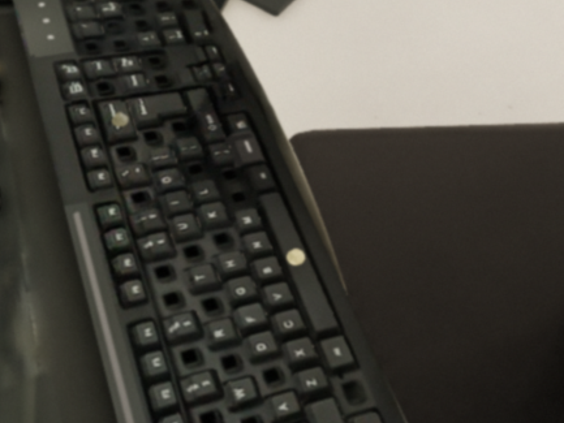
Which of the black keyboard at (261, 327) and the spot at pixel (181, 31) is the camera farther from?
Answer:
the spot at pixel (181, 31)
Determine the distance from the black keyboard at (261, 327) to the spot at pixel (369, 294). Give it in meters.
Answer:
around 0.247 m
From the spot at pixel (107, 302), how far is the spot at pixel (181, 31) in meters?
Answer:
around 0.233 m
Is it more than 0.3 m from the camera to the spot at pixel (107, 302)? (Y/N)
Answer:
Y
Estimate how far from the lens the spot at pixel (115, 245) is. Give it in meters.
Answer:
around 0.511 m
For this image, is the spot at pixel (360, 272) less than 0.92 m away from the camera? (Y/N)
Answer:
Y
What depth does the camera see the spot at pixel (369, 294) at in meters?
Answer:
around 0.716 m
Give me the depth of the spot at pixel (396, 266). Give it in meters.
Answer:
around 0.734 m
